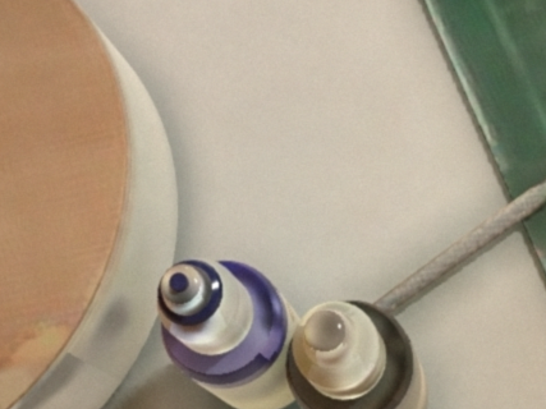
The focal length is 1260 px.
How far does the small purple ink bottle at x=252, y=332 lie from the point of view of this shot? Roughly is fine. Tell me briefly.
It's about 0.24 m away.
Report the depth value at the surface at x=545, y=74. Roughly is fine. Tell me briefly.
Depth: 0.29 m.
At what distance from the camera does the wooden stick at x=526, y=207 appear? Roughly is fine. Tell me briefly.
Depth: 0.28 m.
How much distance lies between the wooden stick at x=526, y=207 and the small purple ink bottle at x=252, y=332, point to point? Roughly is fine. Tell me briefly.
Roughly 0.08 m in a straight line.
the depth at the surface at x=503, y=59? Roughly is fine. Tell me briefly.
It's roughly 0.30 m from the lens.
what is distance of the surface at x=83, y=284 to the camera
Roughly is fine. Tell me briefly.
It's 0.26 m away.
Quick one: depth of the surface at x=87, y=115? Roughly is fine. Tell me briefly.
Looks like 0.27 m.
If I'm looking through this camera, how far away is the surface at x=62, y=202? Roughly is fine. Tell me briefly.
The surface at x=62, y=202 sits about 0.27 m away.
